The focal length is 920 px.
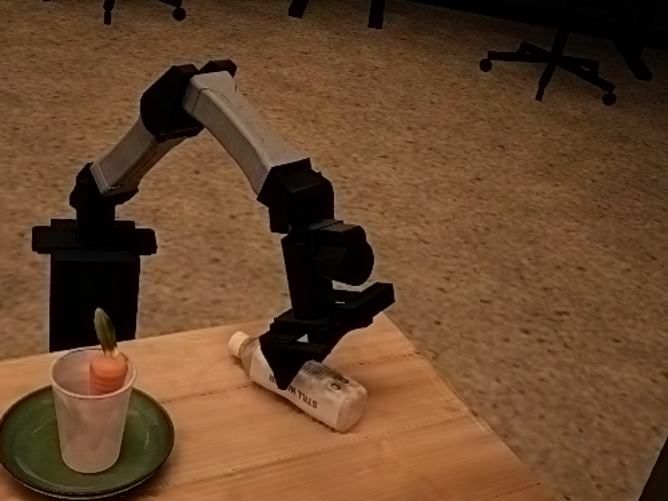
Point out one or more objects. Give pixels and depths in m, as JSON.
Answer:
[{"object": "orange carrot", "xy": [104, 362], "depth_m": 1.029}, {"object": "translucent plastic cup", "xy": [80, 412], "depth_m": 1.006}]

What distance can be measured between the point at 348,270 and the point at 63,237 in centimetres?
63.1

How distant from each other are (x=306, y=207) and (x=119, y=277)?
1.661 feet

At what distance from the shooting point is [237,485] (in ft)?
3.60

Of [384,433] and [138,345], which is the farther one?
[138,345]

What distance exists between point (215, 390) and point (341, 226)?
306 millimetres

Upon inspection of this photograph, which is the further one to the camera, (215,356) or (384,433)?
(215,356)

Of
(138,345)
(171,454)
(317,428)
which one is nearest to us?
(171,454)

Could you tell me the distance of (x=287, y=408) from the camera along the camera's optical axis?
4.072 ft

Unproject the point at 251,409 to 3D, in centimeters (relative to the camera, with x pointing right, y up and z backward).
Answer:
(-11.0, -21.4, -122.6)

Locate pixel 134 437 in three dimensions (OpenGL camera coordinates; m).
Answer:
(-0.246, -0.231, -1.127)

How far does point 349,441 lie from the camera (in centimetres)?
120.2

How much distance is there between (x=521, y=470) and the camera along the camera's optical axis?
1207mm

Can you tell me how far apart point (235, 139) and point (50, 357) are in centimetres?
39.5

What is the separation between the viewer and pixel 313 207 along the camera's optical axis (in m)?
1.14

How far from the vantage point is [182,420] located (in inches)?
46.66

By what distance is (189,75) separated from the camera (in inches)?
47.08

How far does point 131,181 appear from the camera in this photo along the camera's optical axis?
1415 mm
